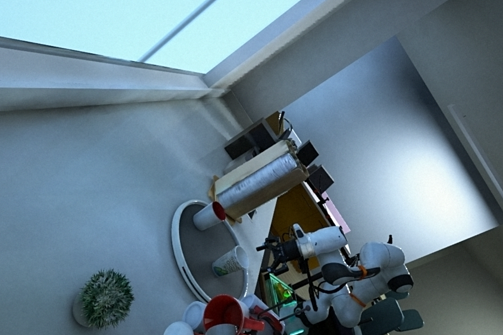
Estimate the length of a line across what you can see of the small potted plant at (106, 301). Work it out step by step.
Real size ~ 11.7 cm
Endpoints: (80, 291), (130, 310)
Size in pixels = sqrt((130 - 80)**2 + (310 - 291)**2) = 53 px
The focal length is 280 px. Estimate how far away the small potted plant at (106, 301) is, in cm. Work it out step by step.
Depth = focal length * real size / size in pixels = 280 * 11.7 / 53 = 61.8 cm
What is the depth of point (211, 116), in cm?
215.5
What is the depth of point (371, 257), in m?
1.140
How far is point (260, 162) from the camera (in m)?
1.381
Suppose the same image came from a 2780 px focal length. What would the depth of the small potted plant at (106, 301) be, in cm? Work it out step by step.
Depth = focal length * real size / size in pixels = 2780 * 11.7 / 53 = 613.7 cm
